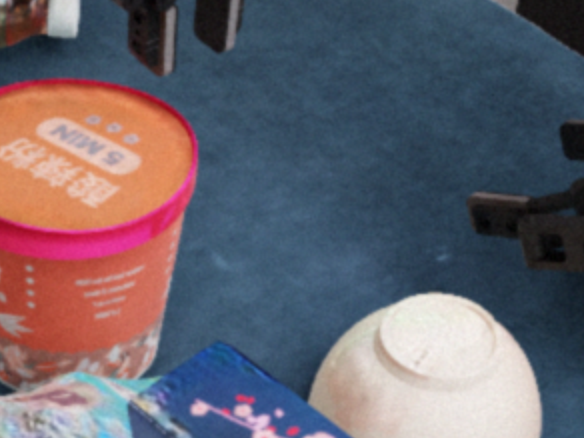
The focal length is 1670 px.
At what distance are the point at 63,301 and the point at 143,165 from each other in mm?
71

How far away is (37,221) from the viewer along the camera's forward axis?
717 millimetres

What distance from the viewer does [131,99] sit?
794 mm

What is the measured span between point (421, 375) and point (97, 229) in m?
0.162

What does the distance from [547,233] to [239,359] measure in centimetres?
24.1

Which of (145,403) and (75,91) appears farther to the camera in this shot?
(75,91)

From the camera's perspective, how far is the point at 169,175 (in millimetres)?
751

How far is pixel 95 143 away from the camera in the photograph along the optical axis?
30.08 inches

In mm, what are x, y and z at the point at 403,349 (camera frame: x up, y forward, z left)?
(-60, 767, -51)

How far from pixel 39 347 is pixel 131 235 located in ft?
0.279

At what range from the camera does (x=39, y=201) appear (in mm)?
728

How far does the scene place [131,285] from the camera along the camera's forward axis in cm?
75.2

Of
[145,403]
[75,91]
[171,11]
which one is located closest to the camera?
[145,403]

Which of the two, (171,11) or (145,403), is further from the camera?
(171,11)

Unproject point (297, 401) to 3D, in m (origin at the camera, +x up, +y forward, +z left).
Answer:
(-0.065, 0.593, -0.002)

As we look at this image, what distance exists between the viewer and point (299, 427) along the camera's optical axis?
0.583 m

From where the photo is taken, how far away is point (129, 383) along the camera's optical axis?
31.13 inches
